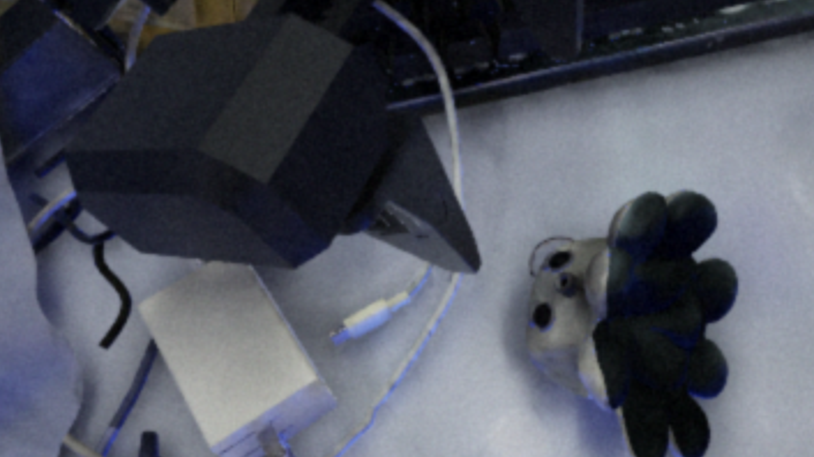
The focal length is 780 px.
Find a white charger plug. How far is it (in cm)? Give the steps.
Location: (259, 411)
Endpoints: (187, 405), (295, 337)
Size in pixels = √((295 - 187)² + (405 - 337)²) = 128 px
Actual size ≈ 4.3 cm
Distance = focal length · actual size / size in pixels = 780 · 4.3 / 128 = 26.2 cm
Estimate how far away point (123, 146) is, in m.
0.144
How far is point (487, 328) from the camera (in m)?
0.311
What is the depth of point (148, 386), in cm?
31.0
